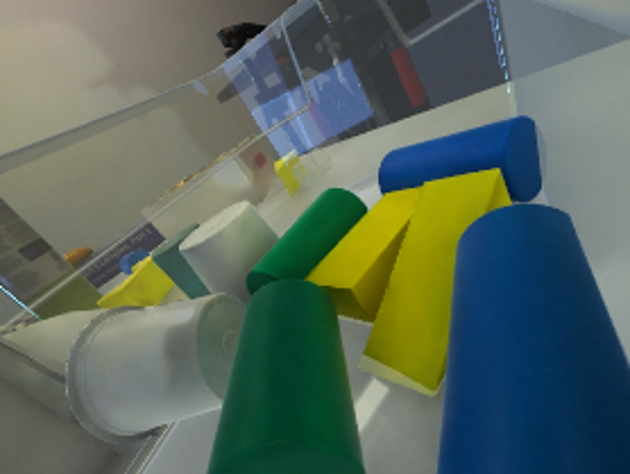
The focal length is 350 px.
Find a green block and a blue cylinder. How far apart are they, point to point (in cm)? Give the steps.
Green block: pixel (302, 447), depth ≈ 6.0 cm
Blue cylinder: pixel (565, 407), depth ≈ 4.1 cm
Offset in the image plane ≈ 3.6 cm
Depth offset = 6.0 - 4.1 = 1.9 cm
Total distance = √(offset in the image plane² + depth offset²) = √(3.6² + 1.9²) = 4.1 cm
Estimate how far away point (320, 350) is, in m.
0.084
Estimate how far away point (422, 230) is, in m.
0.113
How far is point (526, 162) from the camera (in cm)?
12.1
